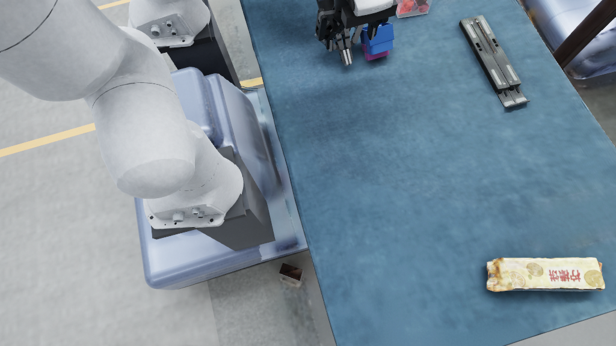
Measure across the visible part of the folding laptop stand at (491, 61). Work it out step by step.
Real span ≈ 6.6 cm
Opposite edges: (481, 68), (505, 54)
Span in the image = √((505 − 481)² + (68 − 54)²) = 28 px
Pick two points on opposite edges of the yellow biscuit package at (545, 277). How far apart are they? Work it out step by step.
Real span ≈ 6.0 cm
Opposite edges: (545, 257), (545, 290)
Span in the image = 290 − 257 = 33 px
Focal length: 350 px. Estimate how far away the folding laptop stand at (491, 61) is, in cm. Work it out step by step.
Depth = focal length × real span ÷ span in the image = 350 × 6.6 ÷ 28 = 82.5 cm
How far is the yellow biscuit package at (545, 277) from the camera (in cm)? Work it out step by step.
Depth = focal length × real span ÷ span in the image = 350 × 6.0 ÷ 33 = 63.6 cm
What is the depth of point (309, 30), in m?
0.945
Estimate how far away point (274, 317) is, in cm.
141.4
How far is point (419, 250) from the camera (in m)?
0.732
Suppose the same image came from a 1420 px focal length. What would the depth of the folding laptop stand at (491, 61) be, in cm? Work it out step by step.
Depth = focal length × real span ÷ span in the image = 1420 × 6.6 ÷ 28 = 334.7 cm
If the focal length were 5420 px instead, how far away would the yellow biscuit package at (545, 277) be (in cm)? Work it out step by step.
Depth = focal length × real span ÷ span in the image = 5420 × 6.0 ÷ 33 = 985.5 cm
